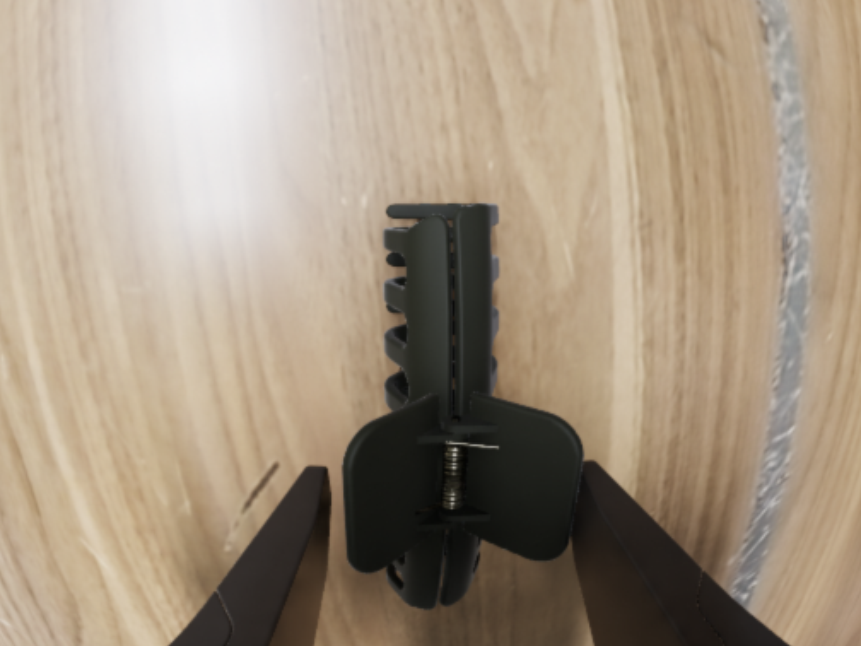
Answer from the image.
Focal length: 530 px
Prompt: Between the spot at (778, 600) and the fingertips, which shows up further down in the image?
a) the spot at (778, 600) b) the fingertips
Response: a) the spot at (778, 600)

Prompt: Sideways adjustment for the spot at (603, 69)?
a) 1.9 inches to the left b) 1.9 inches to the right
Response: b) 1.9 inches to the right

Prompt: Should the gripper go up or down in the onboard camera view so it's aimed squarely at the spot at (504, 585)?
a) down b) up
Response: a) down

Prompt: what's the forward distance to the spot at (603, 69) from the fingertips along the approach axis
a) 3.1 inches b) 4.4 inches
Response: a) 3.1 inches

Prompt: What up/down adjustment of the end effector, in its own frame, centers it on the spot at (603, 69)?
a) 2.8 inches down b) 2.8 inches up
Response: b) 2.8 inches up

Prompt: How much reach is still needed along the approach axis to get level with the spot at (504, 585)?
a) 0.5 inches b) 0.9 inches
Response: b) 0.9 inches

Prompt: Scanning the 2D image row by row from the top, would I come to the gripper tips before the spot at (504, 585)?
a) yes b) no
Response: a) yes

